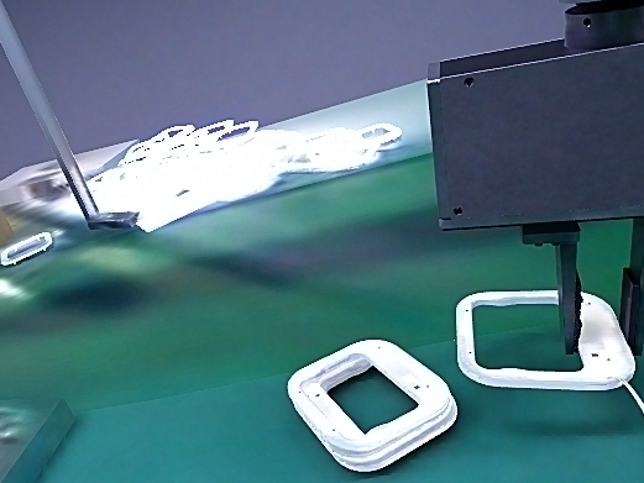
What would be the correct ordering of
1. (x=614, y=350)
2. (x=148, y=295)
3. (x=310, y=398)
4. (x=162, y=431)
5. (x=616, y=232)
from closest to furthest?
(x=614, y=350), (x=310, y=398), (x=162, y=431), (x=616, y=232), (x=148, y=295)

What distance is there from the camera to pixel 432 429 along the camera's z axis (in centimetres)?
36.5

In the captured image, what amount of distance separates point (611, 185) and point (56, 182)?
1201 millimetres

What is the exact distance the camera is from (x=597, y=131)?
28.0cm

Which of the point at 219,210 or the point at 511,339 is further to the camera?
the point at 219,210

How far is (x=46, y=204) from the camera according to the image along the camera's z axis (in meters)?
1.164

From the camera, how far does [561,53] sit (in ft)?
0.900

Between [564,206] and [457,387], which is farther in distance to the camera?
[457,387]

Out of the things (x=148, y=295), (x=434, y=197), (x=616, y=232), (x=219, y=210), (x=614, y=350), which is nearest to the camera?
(x=614, y=350)

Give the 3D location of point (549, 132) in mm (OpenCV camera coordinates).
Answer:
(105, -52, 284)

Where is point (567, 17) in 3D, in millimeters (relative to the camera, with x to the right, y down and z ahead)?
(110, -103, 276)

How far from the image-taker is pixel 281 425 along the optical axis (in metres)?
0.407

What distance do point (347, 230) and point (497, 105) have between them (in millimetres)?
394

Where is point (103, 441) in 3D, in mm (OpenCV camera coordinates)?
(-186, 170, 429)

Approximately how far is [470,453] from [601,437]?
7.3cm

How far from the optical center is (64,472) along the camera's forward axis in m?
0.406

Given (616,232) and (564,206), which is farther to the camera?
(616,232)

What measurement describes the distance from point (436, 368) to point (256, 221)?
398mm

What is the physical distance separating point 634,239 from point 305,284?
314mm

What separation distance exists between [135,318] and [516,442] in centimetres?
41.4

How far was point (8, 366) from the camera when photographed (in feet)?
1.870

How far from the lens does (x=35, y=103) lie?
81.3cm

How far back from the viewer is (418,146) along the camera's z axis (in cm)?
86.0
